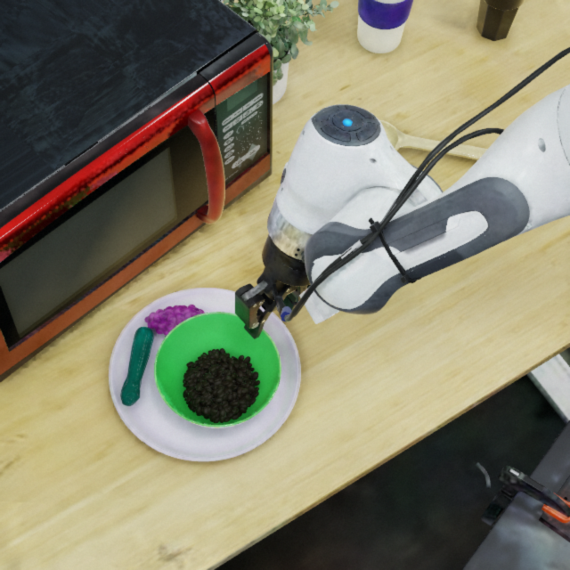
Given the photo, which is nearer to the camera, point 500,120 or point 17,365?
point 17,365

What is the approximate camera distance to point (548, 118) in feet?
3.35

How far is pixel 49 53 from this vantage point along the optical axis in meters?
1.42

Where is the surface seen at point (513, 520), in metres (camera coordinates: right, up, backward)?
(0.298, -0.308, -1.532)

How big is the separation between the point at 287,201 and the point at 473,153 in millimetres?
528

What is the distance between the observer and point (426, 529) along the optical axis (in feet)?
7.52

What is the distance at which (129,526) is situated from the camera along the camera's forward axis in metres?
1.43

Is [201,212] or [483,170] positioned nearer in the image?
[483,170]

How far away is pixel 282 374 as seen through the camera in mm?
1534

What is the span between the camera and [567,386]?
2.42 metres

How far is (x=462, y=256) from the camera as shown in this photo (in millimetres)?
1078

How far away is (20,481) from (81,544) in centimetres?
11.3

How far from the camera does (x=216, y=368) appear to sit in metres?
1.51

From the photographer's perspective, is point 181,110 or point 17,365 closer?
point 181,110

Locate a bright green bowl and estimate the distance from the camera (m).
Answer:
(169, 376), 1.492 m

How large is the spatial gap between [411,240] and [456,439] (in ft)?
4.47

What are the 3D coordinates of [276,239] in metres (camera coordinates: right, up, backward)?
(-0.009, 0.051, -1.298)

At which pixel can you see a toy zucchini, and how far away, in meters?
[137,369], 1.505 meters

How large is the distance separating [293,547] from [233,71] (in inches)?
45.07
